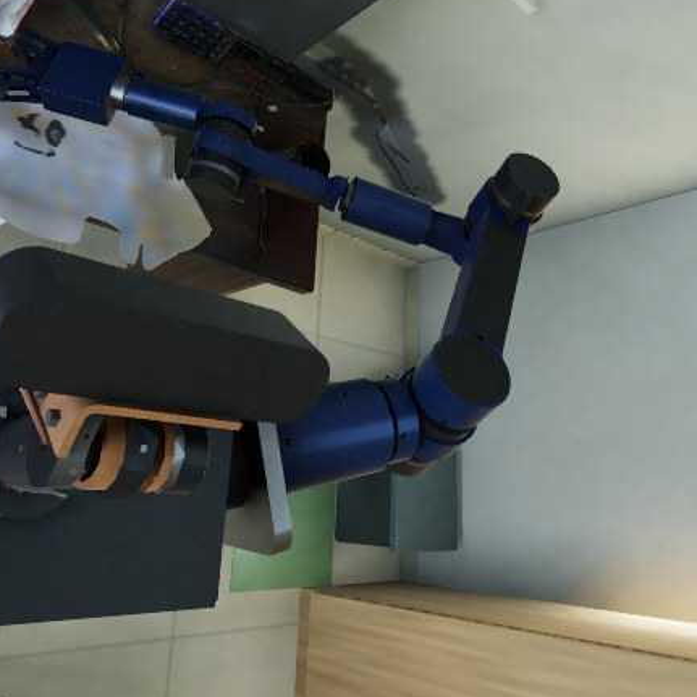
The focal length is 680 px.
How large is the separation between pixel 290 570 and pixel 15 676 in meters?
0.797

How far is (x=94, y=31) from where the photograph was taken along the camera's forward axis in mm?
1048

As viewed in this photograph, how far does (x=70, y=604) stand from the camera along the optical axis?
16.36 inches

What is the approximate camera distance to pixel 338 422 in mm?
629

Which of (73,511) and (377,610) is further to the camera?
(377,610)

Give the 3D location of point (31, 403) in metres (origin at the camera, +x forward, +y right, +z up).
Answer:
(0.296, -0.136, -0.023)

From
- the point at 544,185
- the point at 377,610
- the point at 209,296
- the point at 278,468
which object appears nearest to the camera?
the point at 209,296

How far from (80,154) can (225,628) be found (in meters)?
1.447

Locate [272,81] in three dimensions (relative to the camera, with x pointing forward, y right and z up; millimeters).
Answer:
(1303, -149, 527)

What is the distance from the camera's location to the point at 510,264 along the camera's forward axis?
760 millimetres

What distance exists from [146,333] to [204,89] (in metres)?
1.046

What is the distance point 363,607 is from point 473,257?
145.1 cm

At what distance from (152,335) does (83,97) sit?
2.095ft

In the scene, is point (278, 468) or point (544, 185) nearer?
point (278, 468)

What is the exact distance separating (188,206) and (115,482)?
0.896 metres

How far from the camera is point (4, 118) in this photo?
92.9cm

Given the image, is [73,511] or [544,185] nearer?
[73,511]

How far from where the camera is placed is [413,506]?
2158mm

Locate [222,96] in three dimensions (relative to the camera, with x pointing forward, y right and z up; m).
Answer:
(1.221, -0.232, 0.467)

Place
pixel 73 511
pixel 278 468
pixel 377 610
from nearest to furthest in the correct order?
pixel 73 511 → pixel 278 468 → pixel 377 610

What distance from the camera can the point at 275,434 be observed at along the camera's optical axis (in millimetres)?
564

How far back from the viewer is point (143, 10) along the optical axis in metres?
1.122

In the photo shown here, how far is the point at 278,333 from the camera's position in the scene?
1.060 feet
